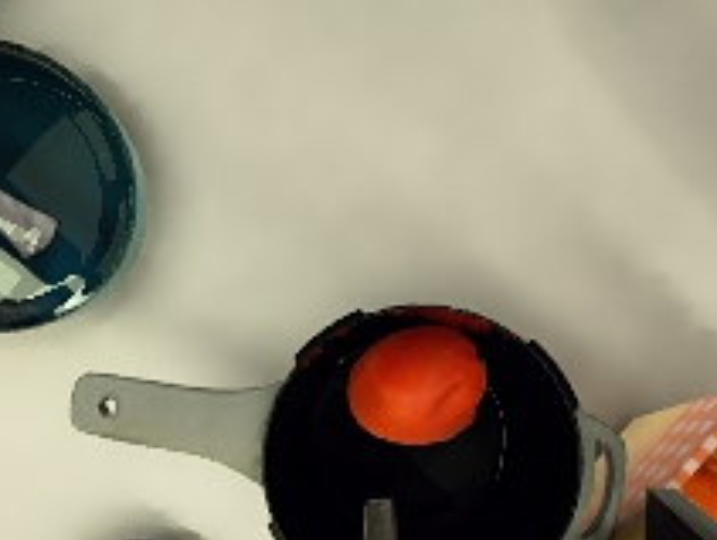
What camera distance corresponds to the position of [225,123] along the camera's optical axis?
31.3 cm

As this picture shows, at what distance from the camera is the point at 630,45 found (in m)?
0.331

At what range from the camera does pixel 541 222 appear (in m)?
0.322

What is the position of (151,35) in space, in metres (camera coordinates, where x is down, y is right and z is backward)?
(-0.094, -0.089, -0.313)

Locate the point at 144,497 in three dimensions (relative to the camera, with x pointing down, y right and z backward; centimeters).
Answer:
(11.0, -10.1, -29.7)

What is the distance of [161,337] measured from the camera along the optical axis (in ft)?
0.994

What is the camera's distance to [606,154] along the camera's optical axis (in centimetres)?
32.7

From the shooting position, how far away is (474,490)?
0.295 meters

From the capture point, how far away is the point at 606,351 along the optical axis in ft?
1.051

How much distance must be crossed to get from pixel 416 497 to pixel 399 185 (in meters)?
0.146

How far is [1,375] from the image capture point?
0.296 metres

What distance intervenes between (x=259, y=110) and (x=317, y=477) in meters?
0.168
